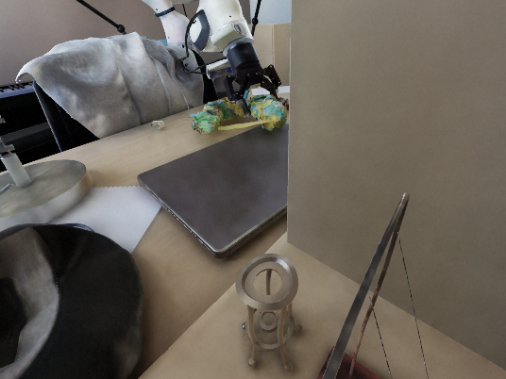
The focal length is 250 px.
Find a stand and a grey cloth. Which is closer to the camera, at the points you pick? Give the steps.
Stand: at (266, 305), depth ~ 15.7 cm
Grey cloth: at (98, 98), depth ~ 62.7 cm
Compare the depths: 15.7 < 62.7
Answer: stand
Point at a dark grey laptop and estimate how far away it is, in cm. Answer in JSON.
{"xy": [227, 174], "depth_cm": 42.7}
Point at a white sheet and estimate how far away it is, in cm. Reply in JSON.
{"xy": [96, 212], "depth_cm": 38.6}
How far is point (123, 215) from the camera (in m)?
0.377
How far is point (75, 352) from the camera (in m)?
0.198
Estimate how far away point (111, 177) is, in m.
0.475
